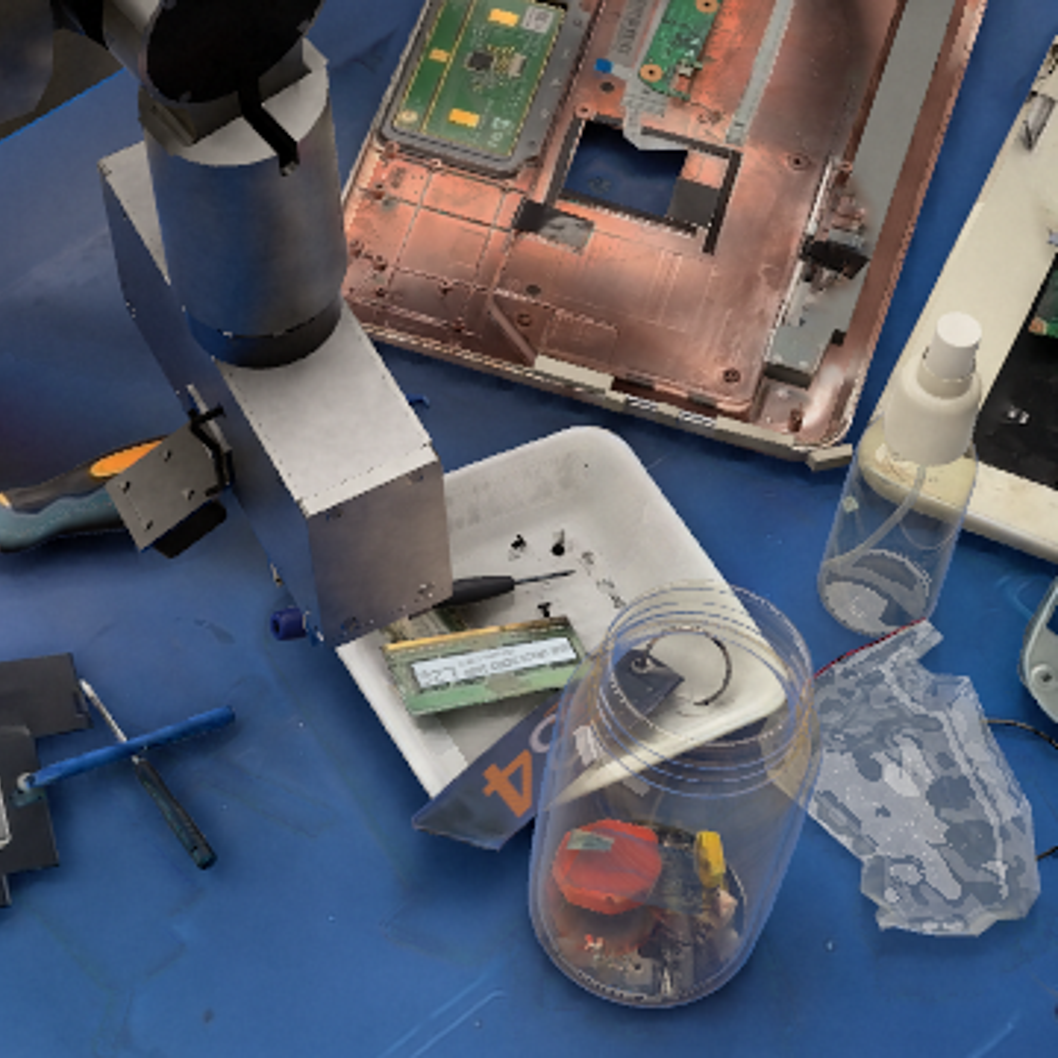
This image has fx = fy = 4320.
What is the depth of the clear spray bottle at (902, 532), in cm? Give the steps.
Actual size: about 4.0 cm
Opposite edges: (837, 511), (955, 549)
Size in pixels = sqrt((955 - 837)^2 + (549 - 511)^2) = 124 px
Distance = focal length * actual size / size in pixels = 4320 * 4.0 / 124 = 139.4 cm
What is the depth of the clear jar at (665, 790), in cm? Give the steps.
Actual size: about 7.8 cm
Opposite edges: (546, 754), (798, 831)
Size in pixels = sqrt((798 - 546)^2 + (831 - 754)^2) = 264 px
Distance = focal length * actual size / size in pixels = 4320 * 7.8 / 264 = 127.6 cm
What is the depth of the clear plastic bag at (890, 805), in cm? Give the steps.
Actual size: about 6.4 cm
Opposite edges: (831, 834), (1001, 753)
Size in pixels = sqrt((1001 - 831)^2 + (834 - 753)^2) = 188 px
Distance = focal length * actual size / size in pixels = 4320 * 6.4 / 188 = 147.1 cm
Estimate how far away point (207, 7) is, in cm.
112.6
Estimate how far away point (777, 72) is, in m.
1.584
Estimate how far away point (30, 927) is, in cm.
136.0
